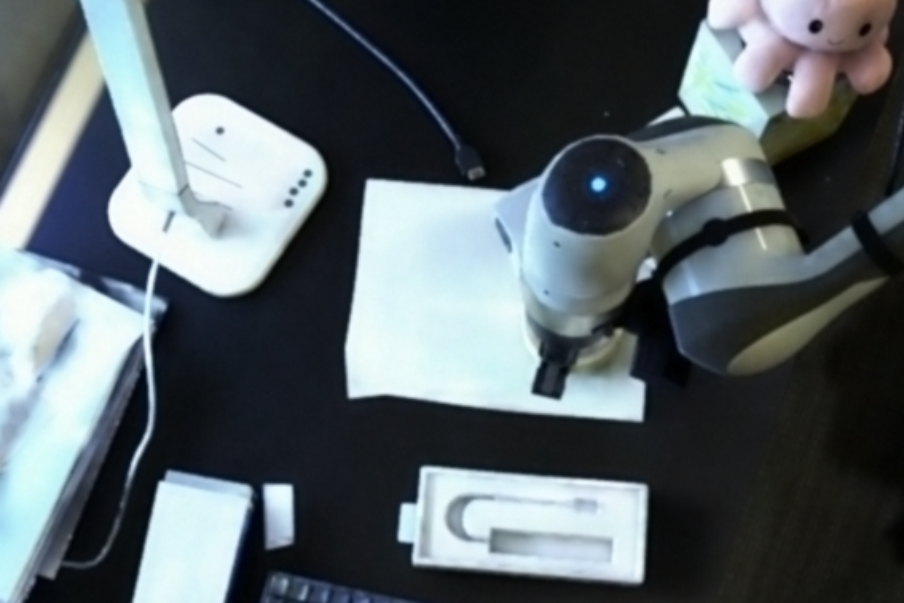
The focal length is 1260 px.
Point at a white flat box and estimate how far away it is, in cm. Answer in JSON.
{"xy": [590, 530], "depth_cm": 114.6}
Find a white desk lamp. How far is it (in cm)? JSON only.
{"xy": [200, 147], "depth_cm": 125.9}
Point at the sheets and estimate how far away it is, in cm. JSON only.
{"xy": [21, 319], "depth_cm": 117.2}
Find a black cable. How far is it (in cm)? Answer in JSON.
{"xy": [474, 166], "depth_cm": 124.2}
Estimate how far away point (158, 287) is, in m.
1.24
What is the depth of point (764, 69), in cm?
109.5
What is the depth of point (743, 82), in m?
1.11
